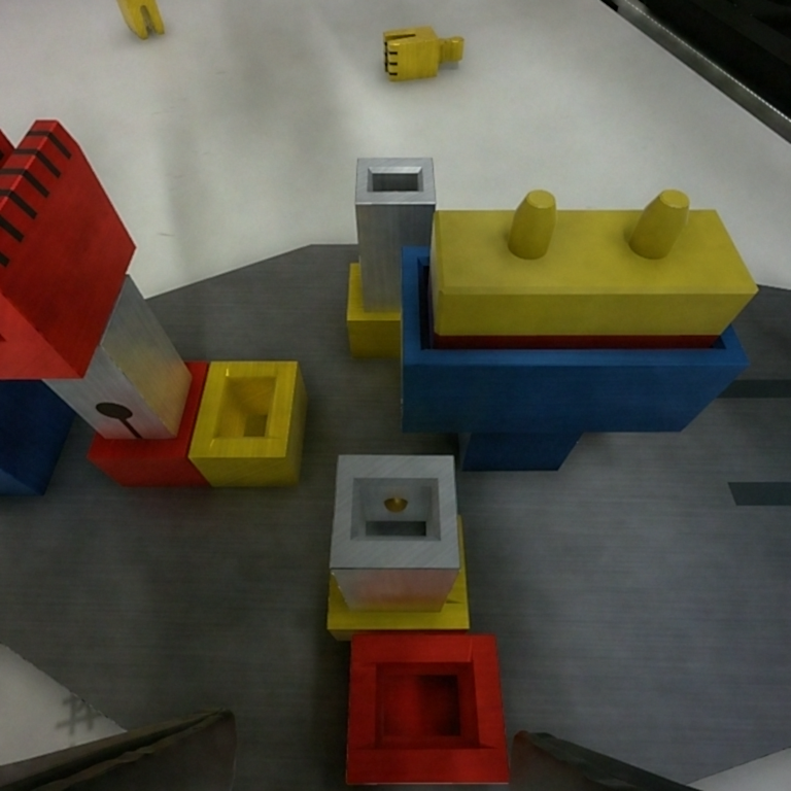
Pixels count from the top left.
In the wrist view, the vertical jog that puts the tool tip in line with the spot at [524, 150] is 0.133 m up.
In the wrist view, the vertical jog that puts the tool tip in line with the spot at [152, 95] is 0.174 m up.
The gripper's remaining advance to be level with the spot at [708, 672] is 0.044 m.
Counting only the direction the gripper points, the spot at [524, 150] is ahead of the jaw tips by 0.247 m.
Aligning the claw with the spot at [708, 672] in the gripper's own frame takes 0.087 m right and 0.034 m down.
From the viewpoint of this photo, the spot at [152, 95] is 0.318 m away.
